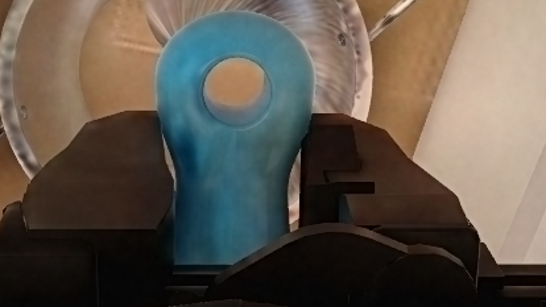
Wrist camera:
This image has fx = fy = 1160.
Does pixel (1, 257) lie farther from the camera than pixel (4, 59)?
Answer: No
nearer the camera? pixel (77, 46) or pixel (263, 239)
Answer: Pixel (263, 239)
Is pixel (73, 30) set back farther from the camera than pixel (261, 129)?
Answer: Yes
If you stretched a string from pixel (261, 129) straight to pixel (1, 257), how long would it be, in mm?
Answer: Roughly 49 mm
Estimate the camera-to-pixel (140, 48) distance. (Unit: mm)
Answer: Roughly 327 mm
